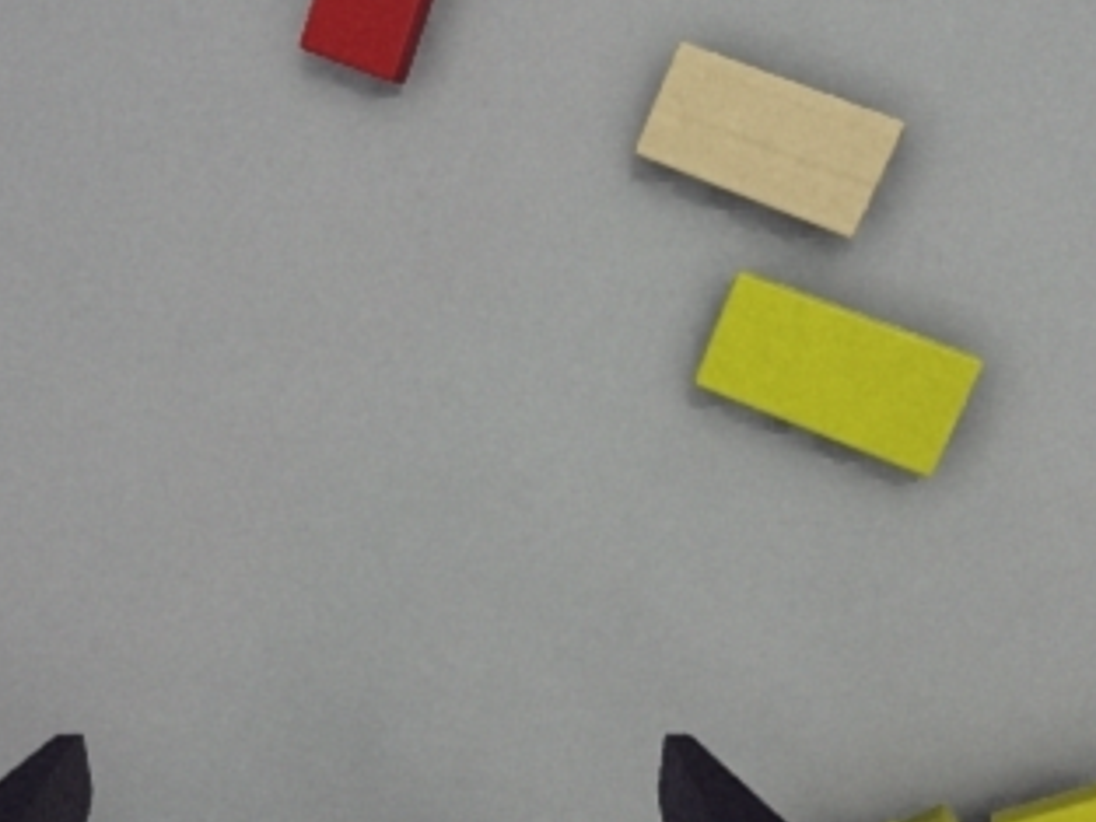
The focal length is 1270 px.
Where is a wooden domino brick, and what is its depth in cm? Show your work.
Pixel: (698, 113)
Endpoints: (658, 95), (880, 181)
Size in the image = √((880 - 658)² + (181 - 95)²) = 238 px
Physical size ≈ 4.0 cm
Depth = focal length × physical size / size in the image = 1270 × 4.0 / 238 = 21.3 cm
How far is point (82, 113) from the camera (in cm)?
27.1
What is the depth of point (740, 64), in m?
0.214
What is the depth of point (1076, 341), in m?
0.207
